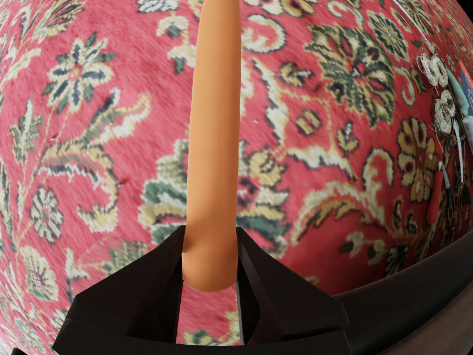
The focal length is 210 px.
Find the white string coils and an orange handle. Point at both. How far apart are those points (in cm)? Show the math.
White string coils: at (441, 124), depth ≈ 17.8 cm
Orange handle: at (215, 149), depth ≈ 8.5 cm
Offset across the image ≈ 35.5 cm
Depth offset = 17.8 - 8.5 = 9.3 cm
Total distance = √(offset across the image² + depth offset²) = √(35.5² + 9.3²) = 36.7 cm
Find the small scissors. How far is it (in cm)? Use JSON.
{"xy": [450, 197], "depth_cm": 18.8}
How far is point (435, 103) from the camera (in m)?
0.176
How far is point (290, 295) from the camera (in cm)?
4.8
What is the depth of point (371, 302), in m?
0.107
